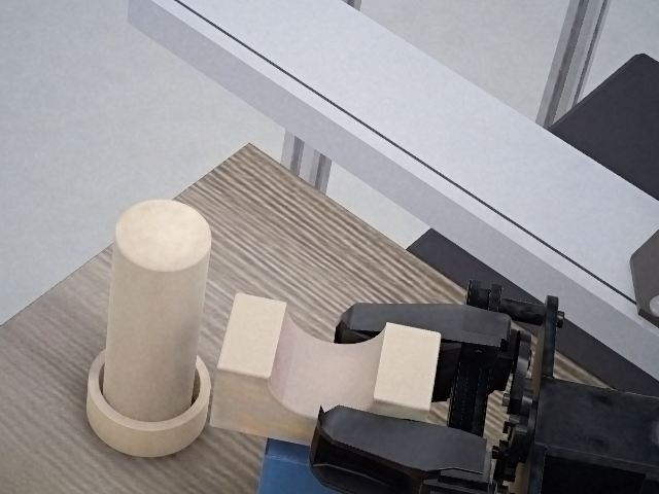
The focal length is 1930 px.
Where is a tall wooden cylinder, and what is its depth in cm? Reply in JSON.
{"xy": [177, 235], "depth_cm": 58.4}
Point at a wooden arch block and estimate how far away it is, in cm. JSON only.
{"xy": [259, 365], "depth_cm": 55.0}
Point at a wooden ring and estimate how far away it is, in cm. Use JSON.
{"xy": [127, 434], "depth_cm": 62.9}
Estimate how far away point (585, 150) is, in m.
1.134
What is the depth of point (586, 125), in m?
1.149
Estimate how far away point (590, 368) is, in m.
1.019
